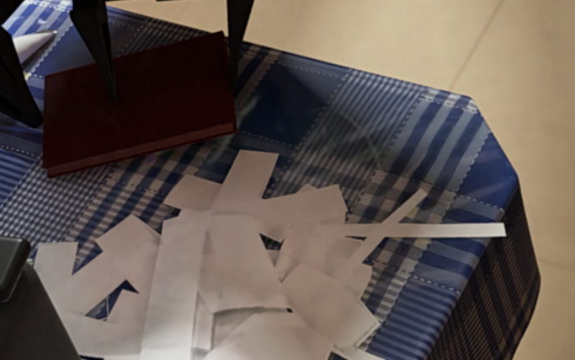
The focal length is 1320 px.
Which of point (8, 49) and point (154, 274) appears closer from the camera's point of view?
point (154, 274)

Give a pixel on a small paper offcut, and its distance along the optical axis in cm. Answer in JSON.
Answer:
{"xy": [338, 313], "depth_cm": 87.9}

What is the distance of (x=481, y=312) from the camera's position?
92.1 cm

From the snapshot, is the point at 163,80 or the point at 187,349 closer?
the point at 187,349

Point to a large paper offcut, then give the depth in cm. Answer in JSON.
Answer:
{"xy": [183, 229], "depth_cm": 94.0}

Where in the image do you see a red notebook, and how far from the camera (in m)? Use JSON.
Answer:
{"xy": [185, 106], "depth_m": 1.001}

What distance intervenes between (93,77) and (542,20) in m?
1.184

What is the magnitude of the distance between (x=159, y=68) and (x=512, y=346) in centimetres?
34.4

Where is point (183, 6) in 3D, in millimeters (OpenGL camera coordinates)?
(-177, 294, -2247)

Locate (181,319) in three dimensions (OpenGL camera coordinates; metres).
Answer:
(-0.071, -0.093, -0.879)

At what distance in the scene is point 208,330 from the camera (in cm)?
87.1

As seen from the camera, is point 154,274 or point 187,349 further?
point 154,274

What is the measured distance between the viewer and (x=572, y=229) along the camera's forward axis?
5.942 ft

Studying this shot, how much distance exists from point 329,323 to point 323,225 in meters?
0.085

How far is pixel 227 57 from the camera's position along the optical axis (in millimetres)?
1044

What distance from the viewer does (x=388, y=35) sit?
211.7 cm

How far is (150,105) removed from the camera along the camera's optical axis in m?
1.011

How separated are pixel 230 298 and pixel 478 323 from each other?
17.7 centimetres

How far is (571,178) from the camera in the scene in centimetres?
187.0

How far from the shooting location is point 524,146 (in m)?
1.922
